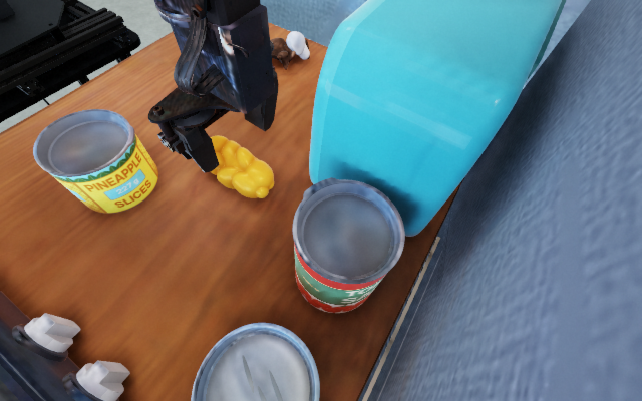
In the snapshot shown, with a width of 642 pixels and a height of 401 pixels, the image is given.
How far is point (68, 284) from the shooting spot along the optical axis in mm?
232

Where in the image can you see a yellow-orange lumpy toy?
(239, 171)

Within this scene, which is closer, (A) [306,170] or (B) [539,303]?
(B) [539,303]

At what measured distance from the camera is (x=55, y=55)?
40.3 centimetres

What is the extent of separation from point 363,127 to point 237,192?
5.96 inches

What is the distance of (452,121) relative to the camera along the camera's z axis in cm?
15.1

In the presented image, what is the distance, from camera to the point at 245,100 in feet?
0.577

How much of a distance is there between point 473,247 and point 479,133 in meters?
0.075

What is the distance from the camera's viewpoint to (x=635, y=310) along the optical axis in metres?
0.062

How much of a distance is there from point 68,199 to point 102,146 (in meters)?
0.071

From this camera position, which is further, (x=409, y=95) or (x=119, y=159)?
(x=119, y=159)

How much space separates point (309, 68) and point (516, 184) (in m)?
0.289

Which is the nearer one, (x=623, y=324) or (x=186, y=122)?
(x=623, y=324)

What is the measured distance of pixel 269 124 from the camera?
262 millimetres

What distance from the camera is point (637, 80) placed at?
0.360ft

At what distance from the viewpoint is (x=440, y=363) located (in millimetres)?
141

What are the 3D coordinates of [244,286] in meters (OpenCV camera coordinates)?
(-0.060, 0.067, 0.239)

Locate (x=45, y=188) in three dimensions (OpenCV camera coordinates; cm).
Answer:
(-24.7, -1.0, 27.2)
